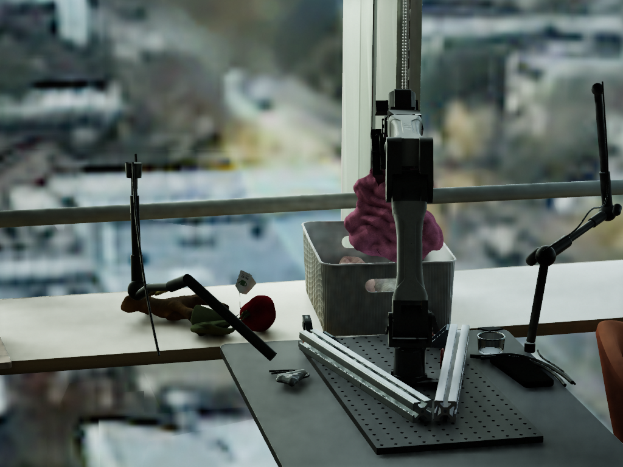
distance from camera to the point at (459, 394)? Measure in m. Roughly is fine. Answer in JSON.
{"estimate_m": 3.4}
Which one is farther, camera-wise: the clear cup at pixel (489, 338) or the point at (488, 466)? Answer in JSON.
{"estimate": "clear cup at pixel (489, 338)"}
Is the point at (380, 17) or the point at (389, 143) the nearer one? Answer in JSON.
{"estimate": "point at (389, 143)"}
What is the Euclidean distance between the point at (380, 17) and the flat black case at pixel (536, 379)? Measure in m. Roughly is fine. Answer in JSON.
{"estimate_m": 1.2}
does the camera sit more than 2.1 metres from the red plush toy at pixel (254, 318)
Answer in JSON.
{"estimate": true}
